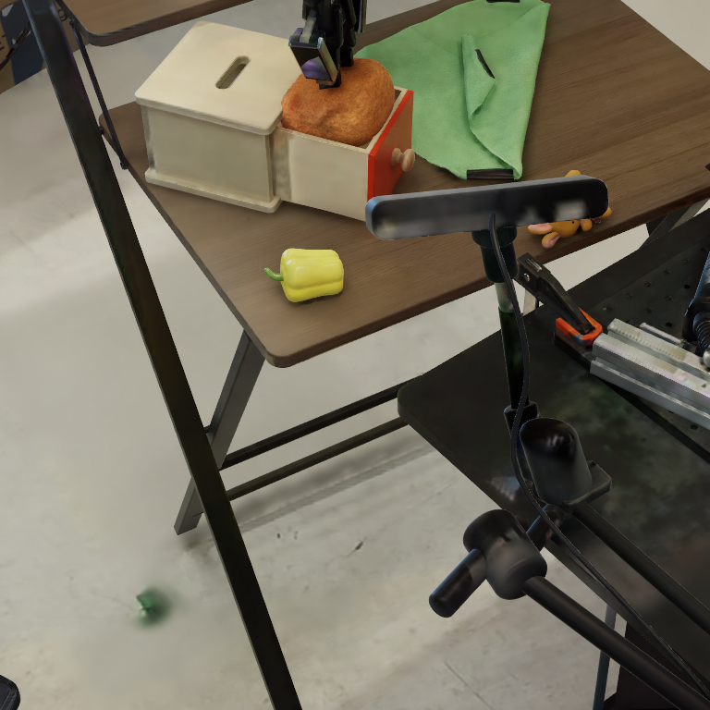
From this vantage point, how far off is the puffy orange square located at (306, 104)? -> 5.1 ft
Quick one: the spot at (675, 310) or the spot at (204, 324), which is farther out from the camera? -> The spot at (204, 324)
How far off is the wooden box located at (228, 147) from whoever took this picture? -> 5.2 ft
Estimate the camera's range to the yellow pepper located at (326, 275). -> 4.9 ft
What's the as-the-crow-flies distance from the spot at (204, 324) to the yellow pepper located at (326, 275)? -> 3.5 ft
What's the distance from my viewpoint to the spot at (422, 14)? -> 6.1 ft
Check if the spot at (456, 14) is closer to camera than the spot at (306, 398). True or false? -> True
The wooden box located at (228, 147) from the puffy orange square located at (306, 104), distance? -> 0.3 ft
